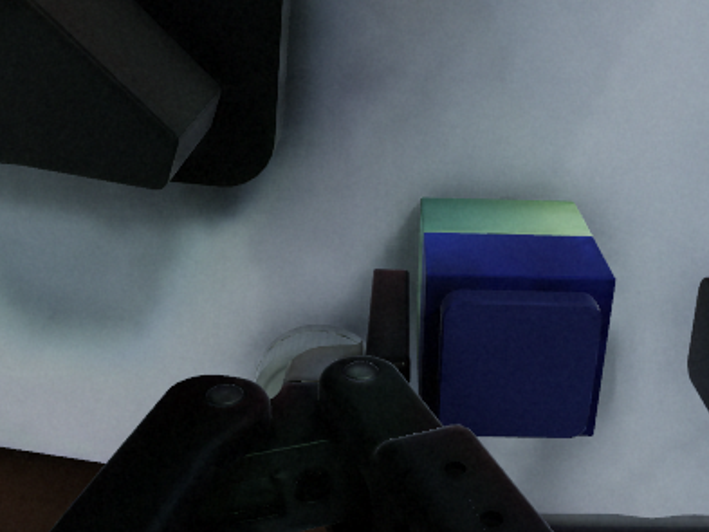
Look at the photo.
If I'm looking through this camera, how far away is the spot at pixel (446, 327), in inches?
Roughly 5.6 inches.
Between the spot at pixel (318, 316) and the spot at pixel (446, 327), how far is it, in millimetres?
Roughly 54 millimetres.
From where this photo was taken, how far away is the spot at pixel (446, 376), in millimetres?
Roughly 146 millimetres.
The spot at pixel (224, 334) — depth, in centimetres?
Roughly 19.5 centimetres.
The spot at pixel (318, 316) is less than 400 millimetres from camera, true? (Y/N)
Y.
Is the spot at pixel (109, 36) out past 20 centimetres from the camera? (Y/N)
N.
